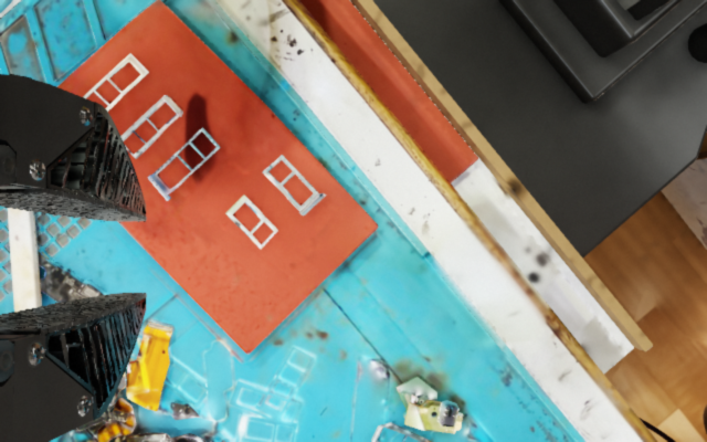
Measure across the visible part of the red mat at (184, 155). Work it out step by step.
Real size ≈ 17.6 cm
Opposite edges: (88, 57), (314, 289)
Apparent size = √((314 − 88)² + (289 − 57)²) = 324 px
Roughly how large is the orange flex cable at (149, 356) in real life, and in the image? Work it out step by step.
Real size ≈ 4.6 cm
Opposite edges: (138, 404), (158, 323)
Apparent size = √((158 − 138)² + (404 − 323)²) = 83 px
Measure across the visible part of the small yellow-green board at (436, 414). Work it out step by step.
Real size ≈ 3.3 cm
Opposite edges: (406, 410), (462, 419)
Apparent size = √((462 − 406)² + (419 − 410)²) = 57 px
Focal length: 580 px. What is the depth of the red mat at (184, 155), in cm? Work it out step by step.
Depth = focal length × real size ÷ apparent size = 580 × 17.6 ÷ 324 = 31.5 cm
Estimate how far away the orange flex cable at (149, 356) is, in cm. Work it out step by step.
Depth = focal length × real size ÷ apparent size = 580 × 4.6 ÷ 83 = 32.1 cm
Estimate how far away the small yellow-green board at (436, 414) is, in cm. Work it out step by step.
Depth = focal length × real size ÷ apparent size = 580 × 3.3 ÷ 57 = 33.6 cm
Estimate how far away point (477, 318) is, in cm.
33.3
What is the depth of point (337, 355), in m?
0.332
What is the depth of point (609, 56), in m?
0.796
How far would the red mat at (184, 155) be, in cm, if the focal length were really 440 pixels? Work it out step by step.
Depth = focal length × real size ÷ apparent size = 440 × 17.6 ÷ 324 = 23.9 cm
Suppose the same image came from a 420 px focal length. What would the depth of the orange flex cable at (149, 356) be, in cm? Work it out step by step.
Depth = focal length × real size ÷ apparent size = 420 × 4.6 ÷ 83 = 23.3 cm
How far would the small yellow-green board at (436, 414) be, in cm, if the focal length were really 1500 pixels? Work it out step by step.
Depth = focal length × real size ÷ apparent size = 1500 × 3.3 ÷ 57 = 86.8 cm
